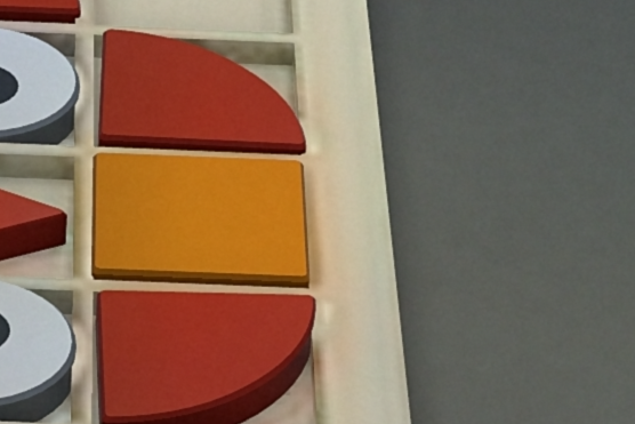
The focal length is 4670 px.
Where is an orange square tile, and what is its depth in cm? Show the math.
Location: (231, 242)
Edge pixels: (92, 216), (306, 224)
Span in the image = √((306 − 92)² + (224 − 216)²) = 214 px
Actual span ≈ 2.6 cm
Depth = focal length × actual span ÷ span in the image = 4670 × 2.6 ÷ 214 = 56.7 cm
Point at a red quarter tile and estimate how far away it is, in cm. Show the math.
Location: (251, 344)
Edge pixels: (97, 358), (306, 363)
Span in the image = √((306 − 97)² + (363 − 358)²) = 209 px
Actual span ≈ 2.5 cm
Depth = focal length × actual span ÷ span in the image = 4670 × 2.5 ÷ 209 = 55.9 cm
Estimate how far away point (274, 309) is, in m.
0.551
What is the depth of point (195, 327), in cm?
54.7
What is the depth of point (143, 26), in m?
0.613
